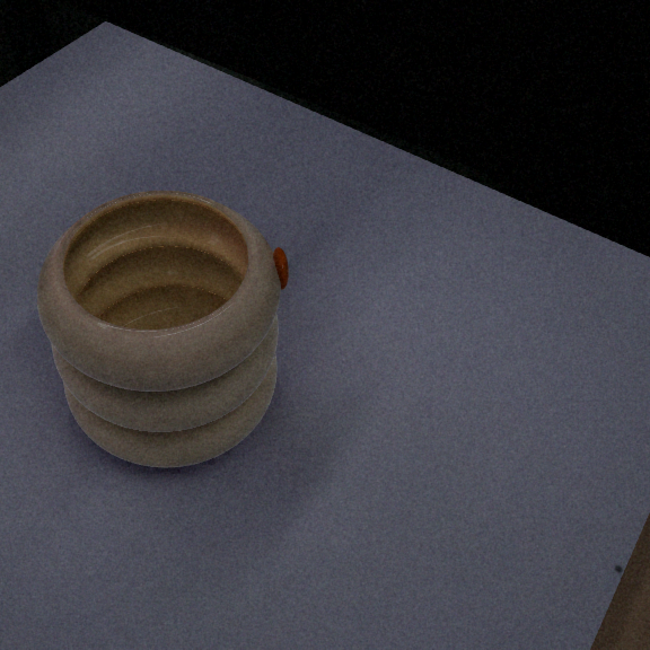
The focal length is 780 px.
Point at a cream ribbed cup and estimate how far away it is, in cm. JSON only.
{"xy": [182, 354], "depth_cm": 30.8}
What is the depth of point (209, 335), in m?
0.31
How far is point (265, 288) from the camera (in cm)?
32.9
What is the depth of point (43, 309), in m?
0.33
